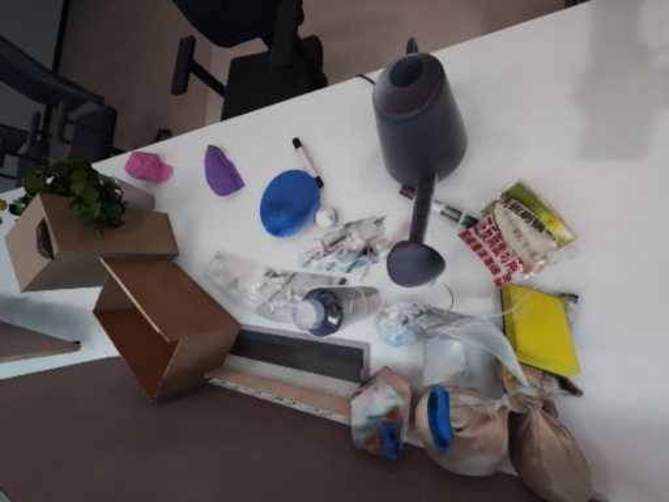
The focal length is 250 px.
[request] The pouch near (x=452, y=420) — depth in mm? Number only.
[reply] 304
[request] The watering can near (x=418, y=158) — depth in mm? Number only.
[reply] 376
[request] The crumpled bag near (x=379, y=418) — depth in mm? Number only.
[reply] 368
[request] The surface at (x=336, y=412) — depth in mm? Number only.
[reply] 431
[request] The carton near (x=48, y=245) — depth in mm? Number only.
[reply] 512
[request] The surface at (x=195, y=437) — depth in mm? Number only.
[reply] 397
